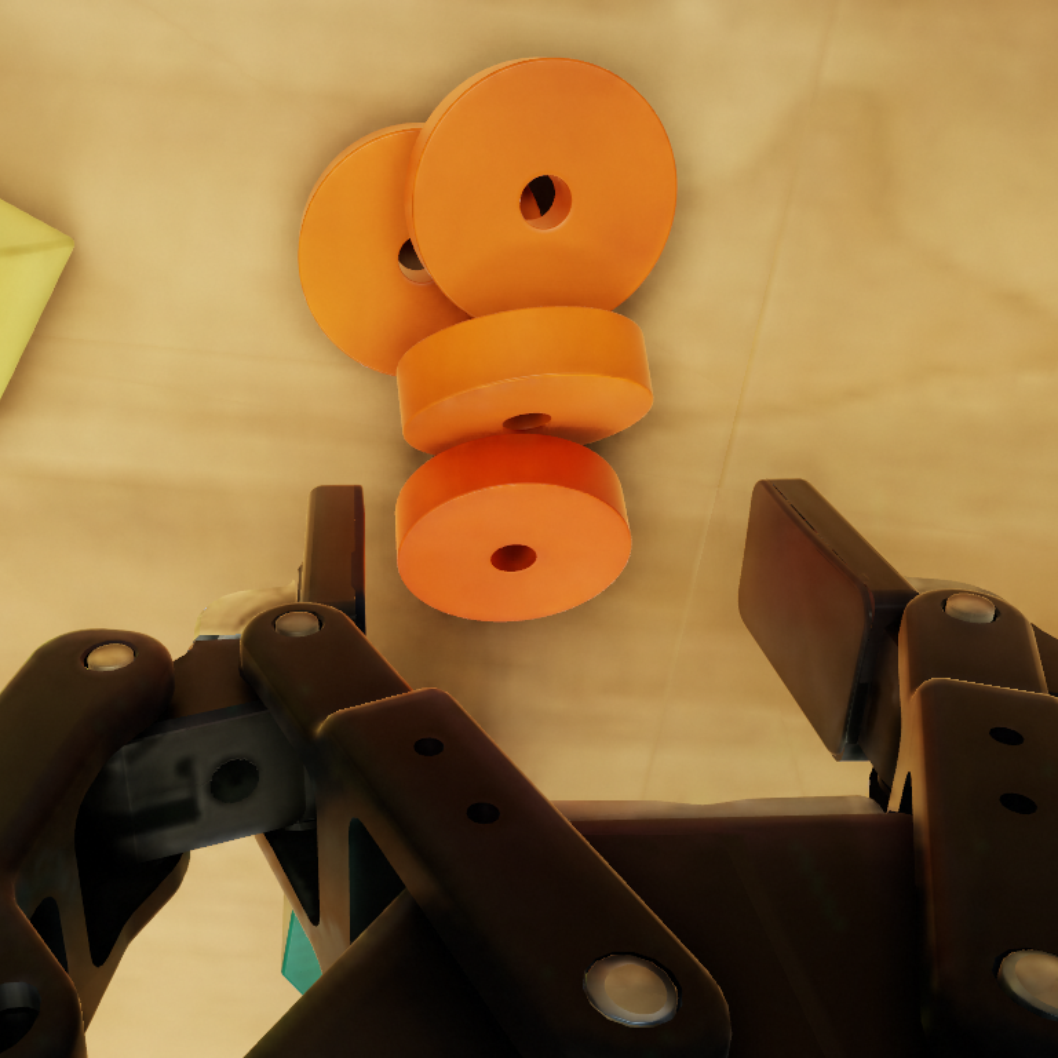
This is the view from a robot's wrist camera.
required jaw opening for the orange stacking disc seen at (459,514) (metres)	0.035
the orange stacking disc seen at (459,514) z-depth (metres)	0.173
